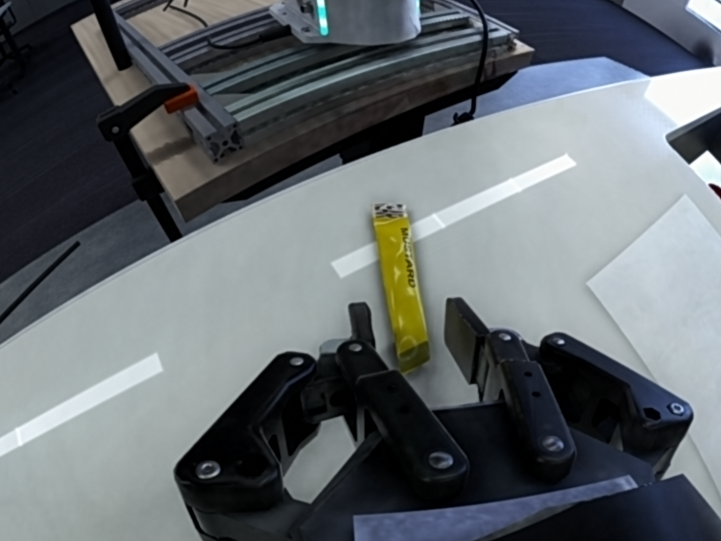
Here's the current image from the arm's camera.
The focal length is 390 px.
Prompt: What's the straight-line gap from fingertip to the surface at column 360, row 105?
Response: 33.4 cm

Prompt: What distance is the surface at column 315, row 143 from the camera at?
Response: 40.5 cm

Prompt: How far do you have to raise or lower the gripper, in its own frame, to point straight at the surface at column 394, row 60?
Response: up 18.7 cm

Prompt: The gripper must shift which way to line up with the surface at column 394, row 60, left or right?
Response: right

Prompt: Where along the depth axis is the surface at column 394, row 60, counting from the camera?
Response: 38.7 cm

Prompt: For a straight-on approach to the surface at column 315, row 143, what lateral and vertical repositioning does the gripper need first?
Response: left 4.2 cm, up 8.1 cm

